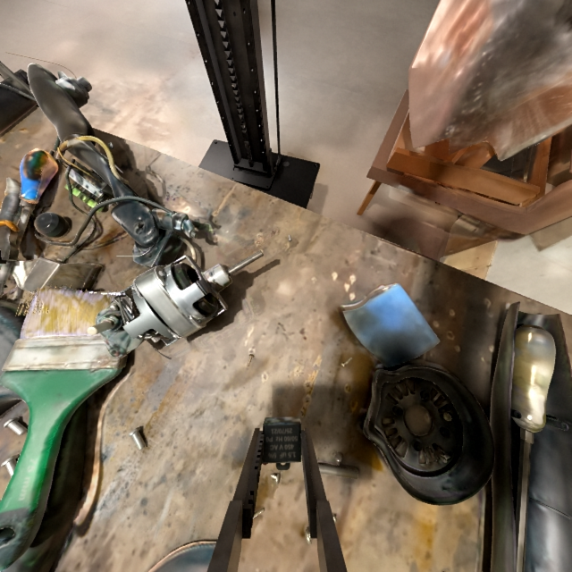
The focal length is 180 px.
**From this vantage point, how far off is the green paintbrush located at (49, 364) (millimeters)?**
About 188 mm.

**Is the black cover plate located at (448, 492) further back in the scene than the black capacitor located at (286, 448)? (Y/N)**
Y.

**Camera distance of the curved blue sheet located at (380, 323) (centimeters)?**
About 21.7 cm.

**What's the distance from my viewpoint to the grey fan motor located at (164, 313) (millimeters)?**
About 165 mm.

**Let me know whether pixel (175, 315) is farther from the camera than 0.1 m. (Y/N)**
Y.

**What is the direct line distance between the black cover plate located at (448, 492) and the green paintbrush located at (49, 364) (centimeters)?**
About 42.1 cm.

